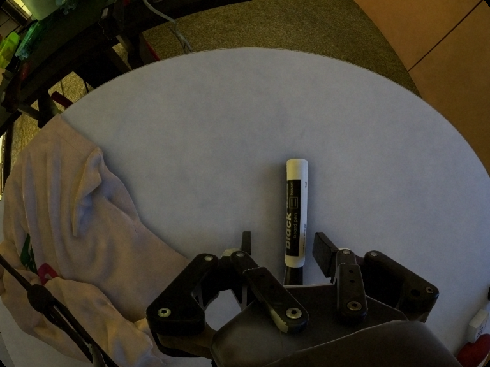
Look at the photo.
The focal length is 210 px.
Operator: So is point (114,236) left of the fingers, or right of them?
[A] right
[B] left
Robot: [B]
Operator: How far should the hand move laterally to line up with point (276,193), in centimetres?
Robot: 0.3 cm to the left
Operator: Where's point (81,101) relative to the claw, left or right?
[A] right
[B] left
Robot: [B]
Operator: Estimate how far from the lens point (276,193) is.
[A] 34.2 cm
[B] 18.4 cm
Robot: [B]
Operator: Which vertical adjustment, up or down in the camera picture, aims the jaws straight at point (81,101)?
[A] down
[B] up
Robot: [B]
